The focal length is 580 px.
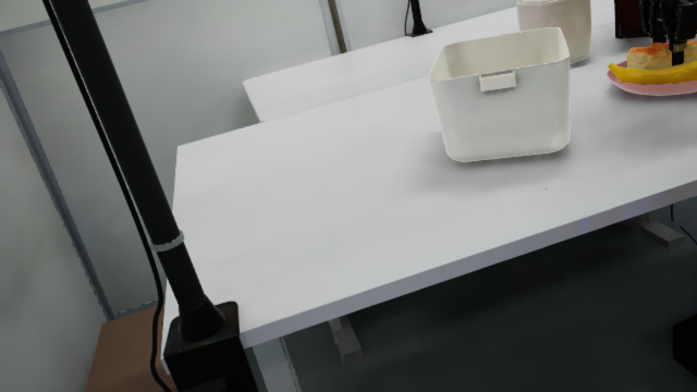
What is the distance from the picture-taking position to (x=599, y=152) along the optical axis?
2.611 ft

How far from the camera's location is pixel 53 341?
153.0 centimetres

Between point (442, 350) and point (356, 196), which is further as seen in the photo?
point (442, 350)

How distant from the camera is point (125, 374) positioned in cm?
149.4

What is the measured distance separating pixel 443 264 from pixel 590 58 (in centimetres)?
80.9

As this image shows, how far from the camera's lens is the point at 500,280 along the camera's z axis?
6.190 ft

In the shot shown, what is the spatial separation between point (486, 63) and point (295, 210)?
0.431m

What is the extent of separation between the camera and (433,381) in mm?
1540

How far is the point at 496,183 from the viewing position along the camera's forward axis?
780mm

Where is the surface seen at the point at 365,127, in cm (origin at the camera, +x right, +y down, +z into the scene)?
(3.3, -13.2, 112.9)

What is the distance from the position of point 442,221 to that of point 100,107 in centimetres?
40.7

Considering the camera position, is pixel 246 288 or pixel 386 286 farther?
pixel 246 288

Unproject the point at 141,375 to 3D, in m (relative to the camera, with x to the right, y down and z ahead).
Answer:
(-0.525, 0.453, 1.476)

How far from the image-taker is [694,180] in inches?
26.52

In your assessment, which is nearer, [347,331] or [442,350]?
[442,350]

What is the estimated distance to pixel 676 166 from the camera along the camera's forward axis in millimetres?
714

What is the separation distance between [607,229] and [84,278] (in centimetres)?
176.3
